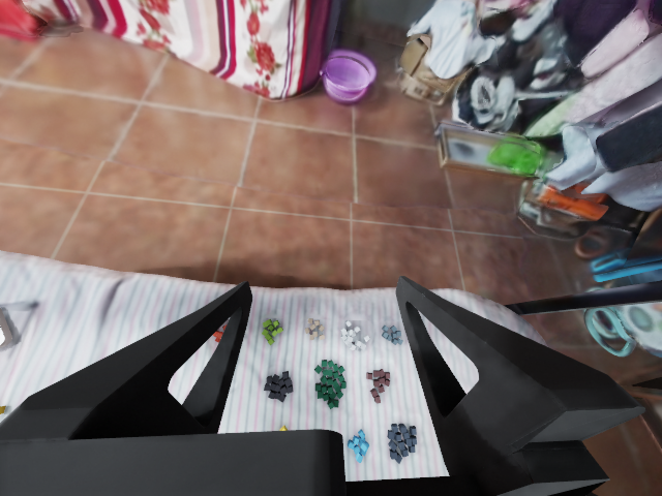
- Say whether the point at column 216, row 312 is located less than 10 cm from the camera that shot this.
- yes
- What depth would a depth sensor at the camera report for the purple wash basin @ column 347, row 78?
- ~138 cm
- Guess how far the point at column 470, row 83 is from the lens.
- ~135 cm
- How much further away from here is the point at column 507, row 171 than the point at column 582, row 207?
- ~31 cm
- Who's farther from the camera here, the point at column 423, row 309 or the point at column 418, row 90?
- the point at column 418, row 90
- How far is the point at column 497, row 72 from me, looking through this camera?
- ~126 cm
